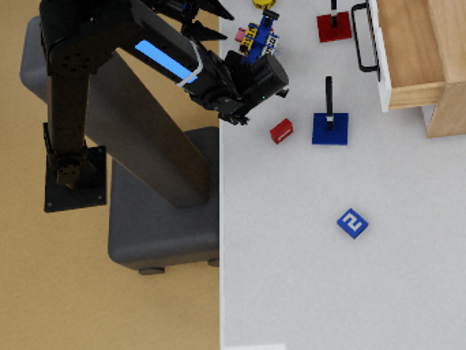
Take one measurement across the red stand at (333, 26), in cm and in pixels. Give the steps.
True size: about 8.1 cm
Edges: (331, 6), (336, 40)
Size in pixels = sqrt((336 - 331)^2 + (40 - 6)^2) = 34 px
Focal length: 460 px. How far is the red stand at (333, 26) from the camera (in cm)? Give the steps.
Depth = focal length * true size / size in pixels = 460 * 8.1 / 34 = 109.6 cm
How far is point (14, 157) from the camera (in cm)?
213.4
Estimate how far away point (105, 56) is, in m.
0.557
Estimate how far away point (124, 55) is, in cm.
221.7
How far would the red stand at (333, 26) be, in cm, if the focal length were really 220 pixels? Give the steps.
Depth = focal length * true size / size in pixels = 220 * 8.1 / 34 = 52.4 cm
